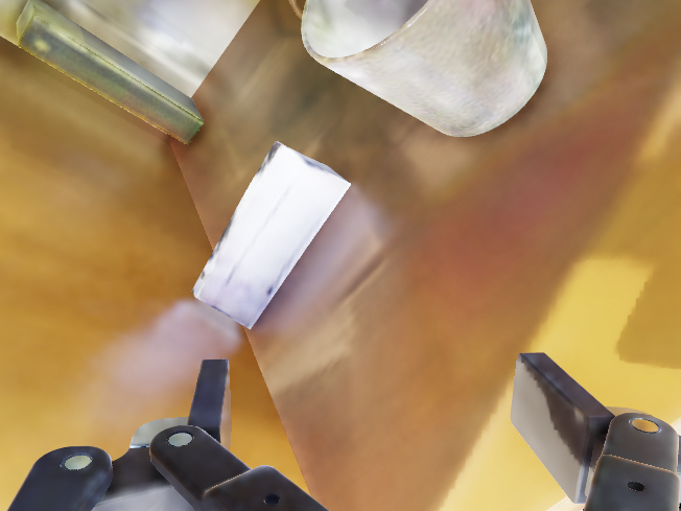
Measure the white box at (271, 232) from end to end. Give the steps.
Real span: about 9.0 cm
Edges: (223, 314), (314, 160)
Span in the image = sqrt((314 - 223)^2 + (314 - 160)^2) = 179 px
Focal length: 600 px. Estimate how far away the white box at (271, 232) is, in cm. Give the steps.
Distance = focal length * real span / span in the image = 600 * 9.0 / 179 = 30.2 cm
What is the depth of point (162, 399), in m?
0.235
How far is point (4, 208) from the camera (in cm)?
25.5
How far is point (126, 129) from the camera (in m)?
0.421
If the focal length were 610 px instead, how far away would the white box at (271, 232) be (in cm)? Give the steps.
Distance = focal length * real span / span in the image = 610 * 9.0 / 179 = 30.7 cm
